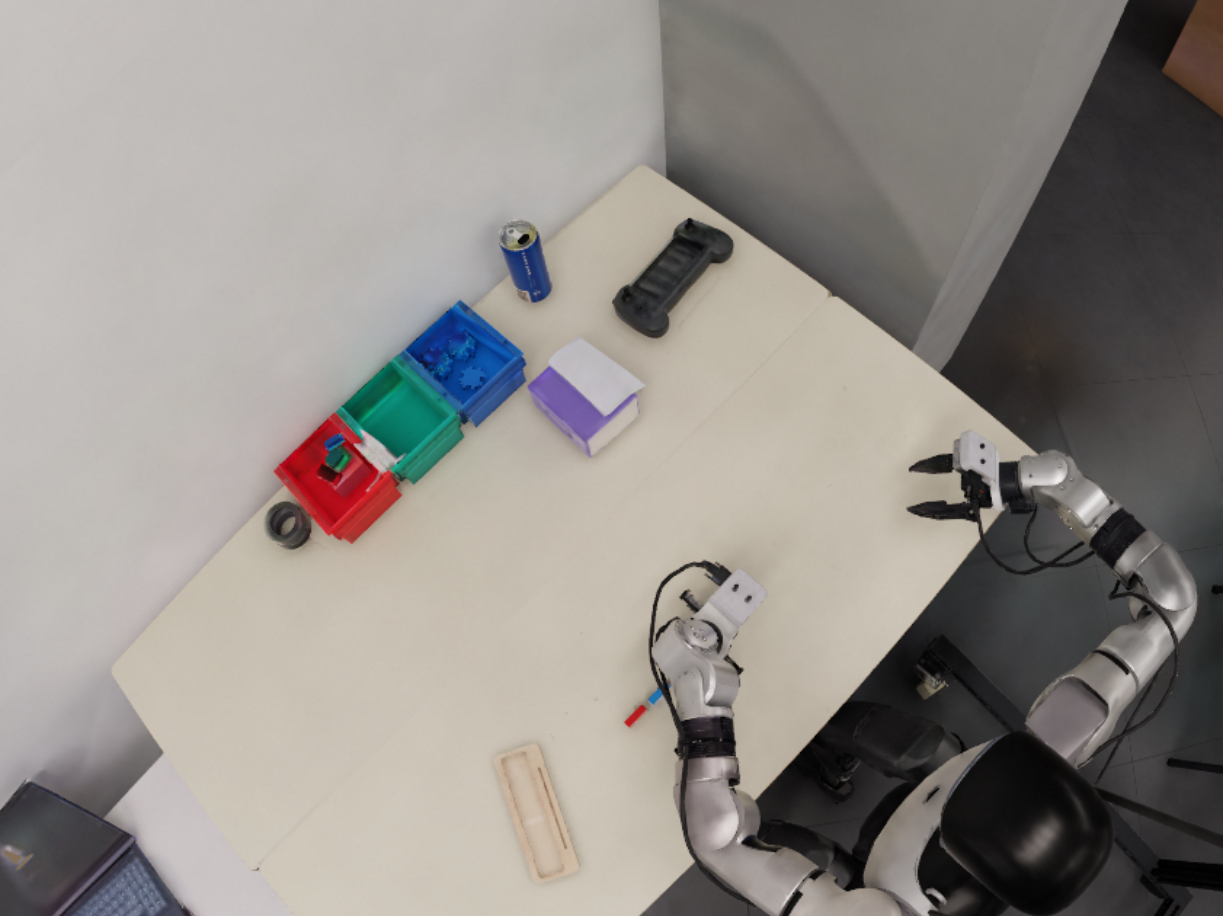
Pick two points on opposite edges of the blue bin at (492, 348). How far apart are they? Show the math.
Physical span ≈ 12.2 cm
Opposite edges: (437, 391), (500, 332)
Apparent span = sqrt((500 - 437)^2 + (391 - 332)^2) = 86 px
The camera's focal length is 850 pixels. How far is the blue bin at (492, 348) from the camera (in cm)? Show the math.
Depth = focal length * physical span / apparent span = 850 * 12.2 / 86 = 120.6 cm
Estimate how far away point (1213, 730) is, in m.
1.607
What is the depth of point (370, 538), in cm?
119.6
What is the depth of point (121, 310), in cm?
79.9
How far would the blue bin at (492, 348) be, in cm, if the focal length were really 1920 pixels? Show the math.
Depth = focal length * physical span / apparent span = 1920 * 12.2 / 86 = 272.4 cm
